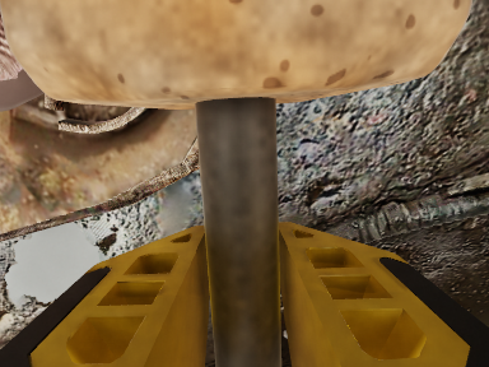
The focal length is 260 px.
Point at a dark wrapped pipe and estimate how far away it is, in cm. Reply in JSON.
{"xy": [483, 203], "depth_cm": 23.5}
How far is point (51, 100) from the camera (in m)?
0.136
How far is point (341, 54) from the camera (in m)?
0.054
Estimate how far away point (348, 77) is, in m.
0.059
